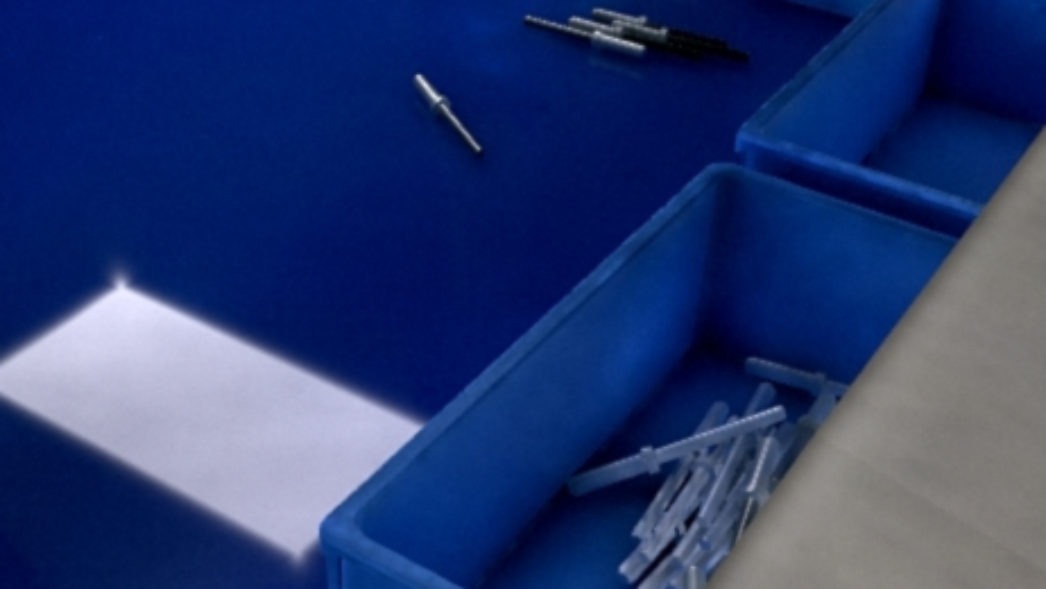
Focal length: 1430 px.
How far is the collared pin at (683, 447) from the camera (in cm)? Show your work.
Real size ~ 4.7 cm
Edge pixels: (568, 486), (785, 414)
Apparent size = sqrt((785 - 568)**2 + (486 - 414)**2) = 229 px
Distance = focal length * real size / apparent size = 1430 * 4.7 / 229 = 29.3 cm
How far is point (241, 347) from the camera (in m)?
0.349
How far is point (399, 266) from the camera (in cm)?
37.7
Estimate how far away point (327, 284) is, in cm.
37.0
